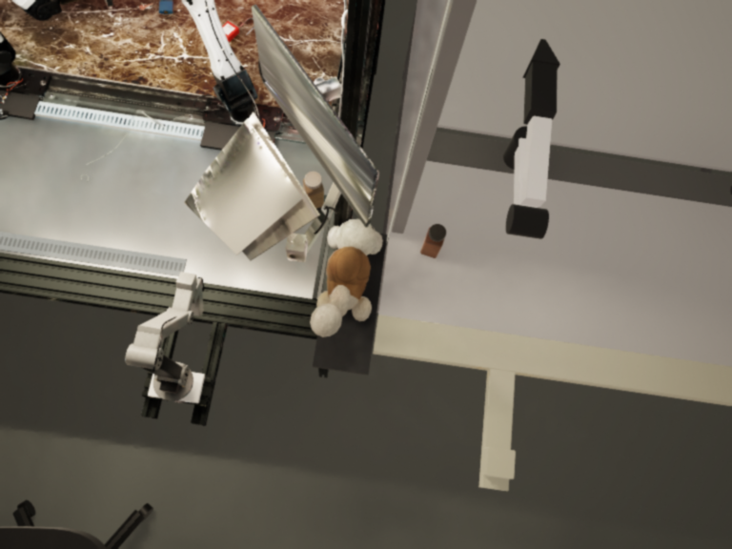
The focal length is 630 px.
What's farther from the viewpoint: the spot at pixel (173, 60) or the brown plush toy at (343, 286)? The spot at pixel (173, 60) is deeper.
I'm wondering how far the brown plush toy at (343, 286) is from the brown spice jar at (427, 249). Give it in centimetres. Estimated: 24 cm.
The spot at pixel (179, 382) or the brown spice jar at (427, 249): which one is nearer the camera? The spot at pixel (179, 382), I think.
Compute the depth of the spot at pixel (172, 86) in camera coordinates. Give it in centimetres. 165 cm or so.
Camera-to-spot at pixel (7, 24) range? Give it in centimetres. 167 cm.
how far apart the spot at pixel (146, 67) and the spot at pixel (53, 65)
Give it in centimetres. 24 cm or so.
